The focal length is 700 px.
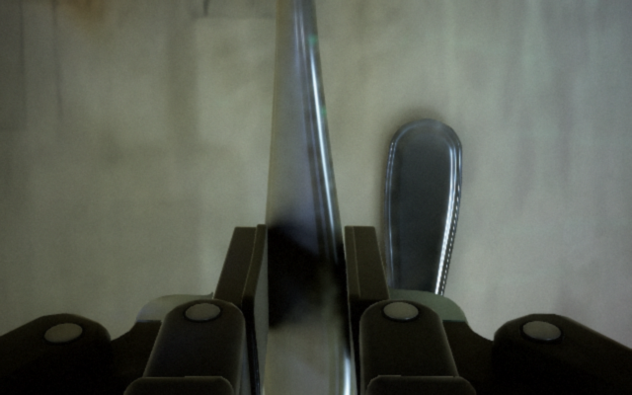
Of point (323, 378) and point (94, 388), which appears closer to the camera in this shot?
point (94, 388)

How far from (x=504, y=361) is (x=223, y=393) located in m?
0.039

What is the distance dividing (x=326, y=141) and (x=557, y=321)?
0.055 metres

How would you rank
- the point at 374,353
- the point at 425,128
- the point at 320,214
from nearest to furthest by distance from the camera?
the point at 374,353 < the point at 320,214 < the point at 425,128

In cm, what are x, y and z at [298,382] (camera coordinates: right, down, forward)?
(-0.3, 3.7, 13.9)

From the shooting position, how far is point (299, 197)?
135mm

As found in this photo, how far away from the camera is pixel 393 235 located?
0.649ft

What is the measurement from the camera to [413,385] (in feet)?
0.250

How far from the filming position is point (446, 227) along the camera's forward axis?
0.199m

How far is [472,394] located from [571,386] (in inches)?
0.72

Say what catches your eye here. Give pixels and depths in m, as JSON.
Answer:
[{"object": "silver spoon", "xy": [411, 151], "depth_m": 0.197}]

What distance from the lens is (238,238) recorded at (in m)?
0.136

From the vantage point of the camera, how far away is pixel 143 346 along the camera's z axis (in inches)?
4.02

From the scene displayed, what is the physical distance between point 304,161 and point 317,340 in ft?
0.114

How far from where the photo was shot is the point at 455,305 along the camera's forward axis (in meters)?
0.114

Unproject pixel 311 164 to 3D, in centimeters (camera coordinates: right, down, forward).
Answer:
(-0.1, -0.6, 13.3)

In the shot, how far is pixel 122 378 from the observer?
9.5 cm

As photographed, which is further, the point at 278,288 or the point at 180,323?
the point at 278,288
